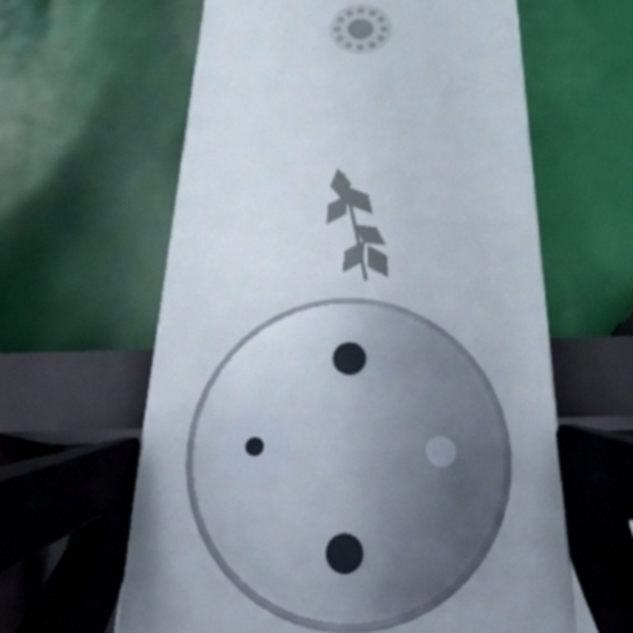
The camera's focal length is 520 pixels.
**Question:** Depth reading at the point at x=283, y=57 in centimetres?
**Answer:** 11.6 cm

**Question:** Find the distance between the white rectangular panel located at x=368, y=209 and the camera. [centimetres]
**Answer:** 10.2 cm

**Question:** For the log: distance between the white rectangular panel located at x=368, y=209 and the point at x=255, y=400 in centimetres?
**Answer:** 4.3 cm

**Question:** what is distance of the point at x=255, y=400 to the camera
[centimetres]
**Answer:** 9.0 cm

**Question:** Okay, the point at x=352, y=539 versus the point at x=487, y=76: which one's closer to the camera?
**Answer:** the point at x=352, y=539

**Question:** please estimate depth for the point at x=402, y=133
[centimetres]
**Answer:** 10.7 cm

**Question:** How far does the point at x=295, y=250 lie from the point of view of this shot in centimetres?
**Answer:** 10.0 cm

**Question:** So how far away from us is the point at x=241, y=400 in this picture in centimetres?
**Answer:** 9.0 cm

